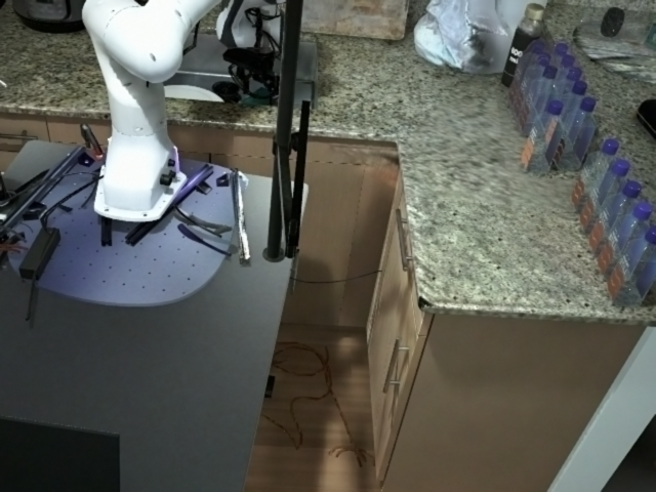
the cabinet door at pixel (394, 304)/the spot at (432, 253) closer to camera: spot at (432, 253)
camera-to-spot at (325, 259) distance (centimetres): 215
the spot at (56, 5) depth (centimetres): 195
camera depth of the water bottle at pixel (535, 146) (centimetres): 172
